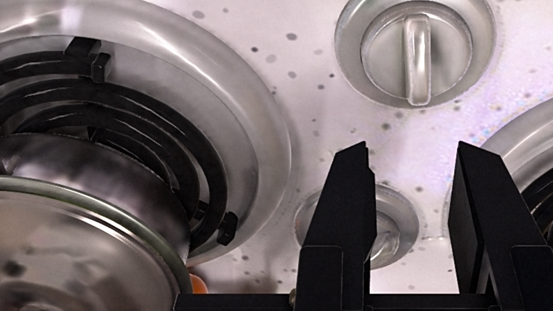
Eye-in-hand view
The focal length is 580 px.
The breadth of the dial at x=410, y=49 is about 1.3 inches.
